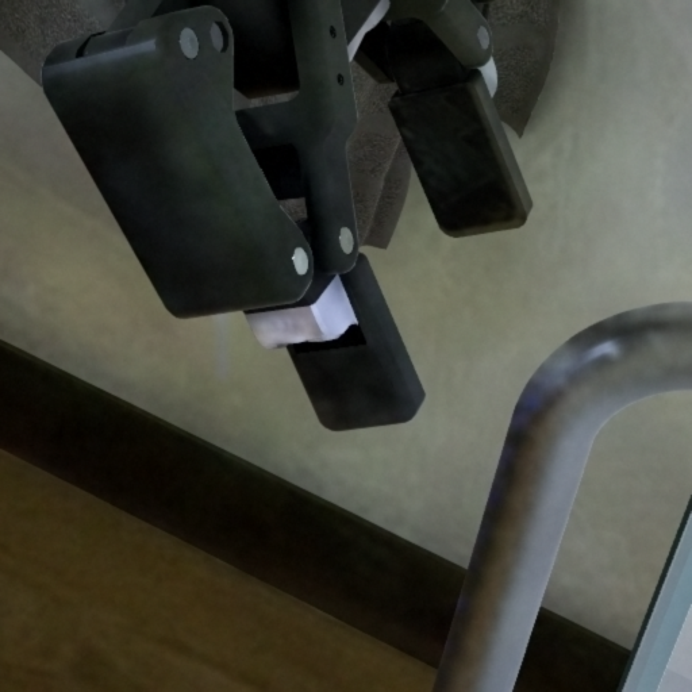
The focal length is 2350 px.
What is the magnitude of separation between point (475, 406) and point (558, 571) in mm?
155

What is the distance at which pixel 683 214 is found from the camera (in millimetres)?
1576

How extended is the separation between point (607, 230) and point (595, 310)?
0.227ft

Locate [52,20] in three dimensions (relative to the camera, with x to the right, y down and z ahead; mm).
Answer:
(-193, -214, 1543)

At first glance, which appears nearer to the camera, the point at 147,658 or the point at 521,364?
the point at 521,364

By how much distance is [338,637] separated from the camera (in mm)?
1937

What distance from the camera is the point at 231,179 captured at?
415 millimetres

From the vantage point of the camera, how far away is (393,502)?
1.854 meters

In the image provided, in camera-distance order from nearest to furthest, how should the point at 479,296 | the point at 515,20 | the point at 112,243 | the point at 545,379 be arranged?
the point at 545,379
the point at 515,20
the point at 479,296
the point at 112,243

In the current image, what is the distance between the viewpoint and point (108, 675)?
1.867 metres

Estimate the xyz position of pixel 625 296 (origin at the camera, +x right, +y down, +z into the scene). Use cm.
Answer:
(19.5, -3.4, 163.7)

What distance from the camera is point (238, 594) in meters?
1.954

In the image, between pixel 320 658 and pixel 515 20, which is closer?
pixel 515 20

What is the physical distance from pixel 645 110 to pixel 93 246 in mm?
507

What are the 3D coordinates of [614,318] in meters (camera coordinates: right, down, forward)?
(0.057, -0.006, 0.500)

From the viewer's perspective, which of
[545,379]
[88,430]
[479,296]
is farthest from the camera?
[88,430]

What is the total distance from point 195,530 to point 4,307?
246 mm

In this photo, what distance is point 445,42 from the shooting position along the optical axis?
1.645 ft

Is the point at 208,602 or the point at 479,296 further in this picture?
the point at 208,602

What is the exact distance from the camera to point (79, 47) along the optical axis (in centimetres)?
41.2

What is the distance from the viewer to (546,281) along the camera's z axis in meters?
1.662

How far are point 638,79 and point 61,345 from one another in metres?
0.609

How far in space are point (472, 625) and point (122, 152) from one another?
180 millimetres
